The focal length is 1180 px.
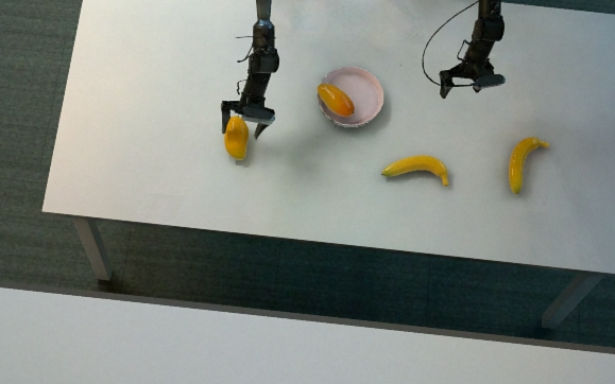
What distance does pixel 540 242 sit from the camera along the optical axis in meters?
3.16

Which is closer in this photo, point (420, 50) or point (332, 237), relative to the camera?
point (332, 237)

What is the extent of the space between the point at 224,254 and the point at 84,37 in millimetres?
931

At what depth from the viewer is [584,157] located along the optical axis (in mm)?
3259

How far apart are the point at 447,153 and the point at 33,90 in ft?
5.24

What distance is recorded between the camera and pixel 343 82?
330.0 cm

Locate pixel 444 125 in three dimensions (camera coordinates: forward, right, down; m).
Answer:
(3.276, 0.380, -0.184)

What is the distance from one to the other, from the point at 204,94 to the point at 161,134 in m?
0.17

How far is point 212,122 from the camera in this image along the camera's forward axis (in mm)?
3248

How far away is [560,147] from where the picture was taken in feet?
10.72

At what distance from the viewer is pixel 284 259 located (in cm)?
390.1

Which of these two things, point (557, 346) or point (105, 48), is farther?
point (557, 346)

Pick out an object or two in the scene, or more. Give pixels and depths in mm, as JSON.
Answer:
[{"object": "yellow banana", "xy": [517, 160], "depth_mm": 3206}]

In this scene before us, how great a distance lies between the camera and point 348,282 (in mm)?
3881

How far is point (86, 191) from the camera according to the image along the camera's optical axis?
3.16m

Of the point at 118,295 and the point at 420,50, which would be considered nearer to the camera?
the point at 420,50

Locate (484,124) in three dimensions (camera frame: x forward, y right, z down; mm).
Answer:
(3282, 493, -188)

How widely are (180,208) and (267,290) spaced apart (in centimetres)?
78.8
